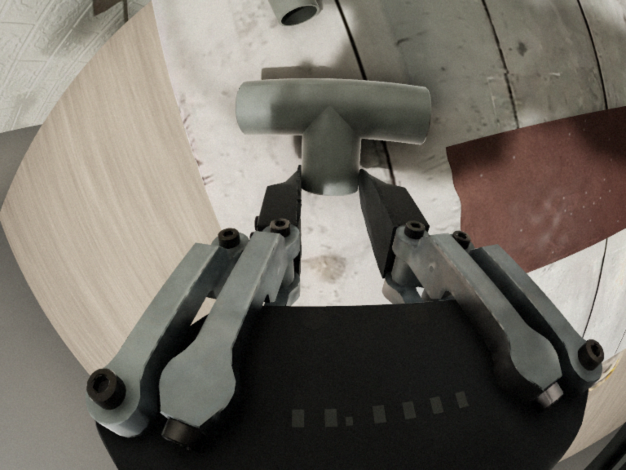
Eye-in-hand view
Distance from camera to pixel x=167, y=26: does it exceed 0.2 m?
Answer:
no
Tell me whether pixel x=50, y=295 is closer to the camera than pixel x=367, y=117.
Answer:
no
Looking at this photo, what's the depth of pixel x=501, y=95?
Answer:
0.110 m
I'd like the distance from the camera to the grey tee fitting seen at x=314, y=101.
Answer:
0.100 m
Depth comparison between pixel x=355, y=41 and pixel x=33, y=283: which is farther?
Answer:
pixel x=33, y=283
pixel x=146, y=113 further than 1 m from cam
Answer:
no
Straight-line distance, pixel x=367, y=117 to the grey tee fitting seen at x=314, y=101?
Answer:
0.022 m
